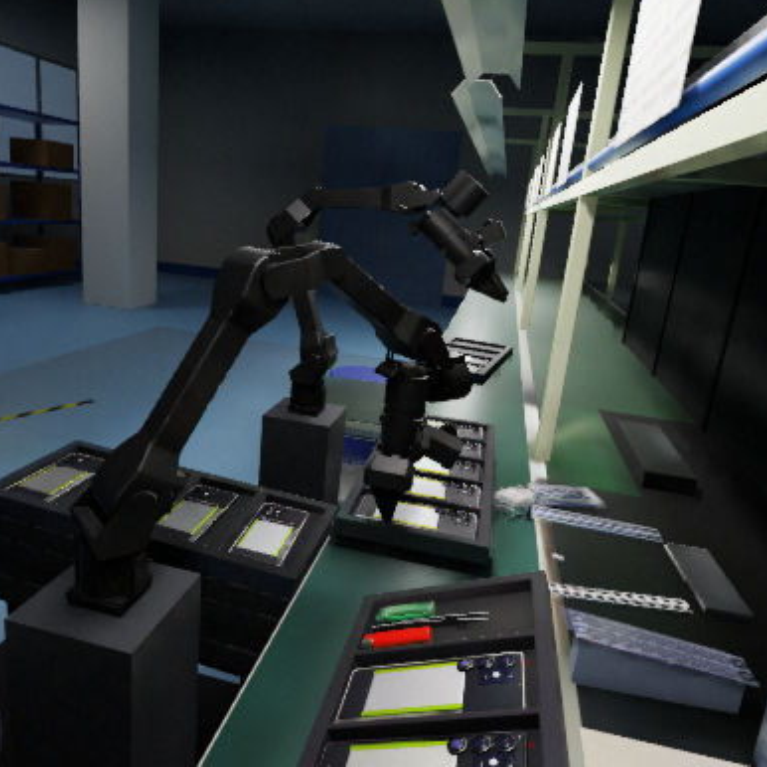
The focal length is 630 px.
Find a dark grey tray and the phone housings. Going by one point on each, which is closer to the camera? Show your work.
Dark grey tray: at (513, 595), depth ≈ 67.2 cm
Phone housings: at (491, 678), depth ≈ 54.3 cm
Comparison: 54.3 < 67.2
Answer: phone housings
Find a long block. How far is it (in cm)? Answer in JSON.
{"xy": [712, 692], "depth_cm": 63.2}
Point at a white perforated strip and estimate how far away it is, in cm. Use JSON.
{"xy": [571, 593], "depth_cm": 81.0}
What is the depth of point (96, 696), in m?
0.606
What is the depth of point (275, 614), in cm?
84.4
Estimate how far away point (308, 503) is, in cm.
103.4
